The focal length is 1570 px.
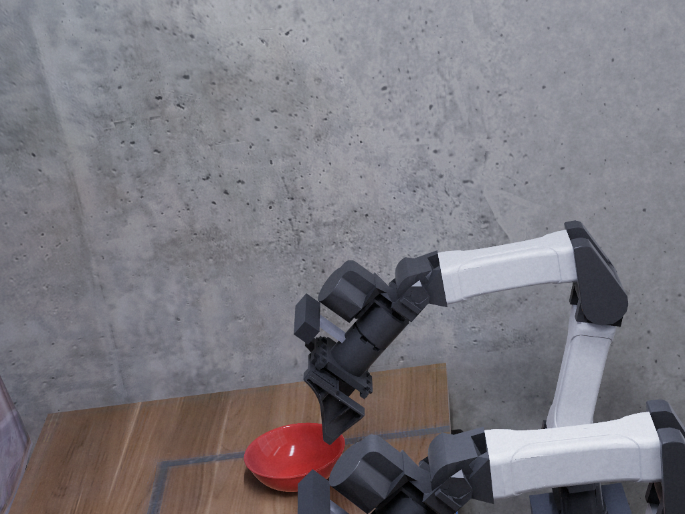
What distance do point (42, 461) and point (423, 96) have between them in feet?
2.947

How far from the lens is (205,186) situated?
8.721 ft

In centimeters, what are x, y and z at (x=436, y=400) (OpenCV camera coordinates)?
(16.0, 24.4, 267.2)

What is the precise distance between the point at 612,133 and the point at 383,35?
41.5cm

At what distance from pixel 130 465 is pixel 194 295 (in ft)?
1.046

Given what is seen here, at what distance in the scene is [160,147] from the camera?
2.631m

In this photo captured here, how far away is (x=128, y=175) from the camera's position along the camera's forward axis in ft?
8.703

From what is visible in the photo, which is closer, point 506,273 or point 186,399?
point 506,273

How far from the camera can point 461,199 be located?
265.8cm

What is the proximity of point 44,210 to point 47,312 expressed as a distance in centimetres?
19.5

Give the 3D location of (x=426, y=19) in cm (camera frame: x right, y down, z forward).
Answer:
(13.5, -38.2, 252.9)

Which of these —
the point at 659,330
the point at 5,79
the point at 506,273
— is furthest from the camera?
the point at 659,330

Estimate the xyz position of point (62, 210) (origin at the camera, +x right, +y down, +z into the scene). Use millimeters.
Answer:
(-478, -79, 2683)

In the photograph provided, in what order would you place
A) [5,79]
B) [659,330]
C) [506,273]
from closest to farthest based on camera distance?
[506,273] → [5,79] → [659,330]

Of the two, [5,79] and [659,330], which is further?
[659,330]

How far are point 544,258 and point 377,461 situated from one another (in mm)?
548

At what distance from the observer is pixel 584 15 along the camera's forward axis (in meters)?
2.520

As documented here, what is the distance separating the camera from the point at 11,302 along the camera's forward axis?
9.050 feet

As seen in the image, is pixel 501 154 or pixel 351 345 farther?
pixel 501 154

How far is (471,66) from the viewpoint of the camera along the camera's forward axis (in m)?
2.560

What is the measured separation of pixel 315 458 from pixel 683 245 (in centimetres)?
72.9

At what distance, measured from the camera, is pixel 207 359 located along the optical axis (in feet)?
9.179

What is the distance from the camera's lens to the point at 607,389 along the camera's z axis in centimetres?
280.5
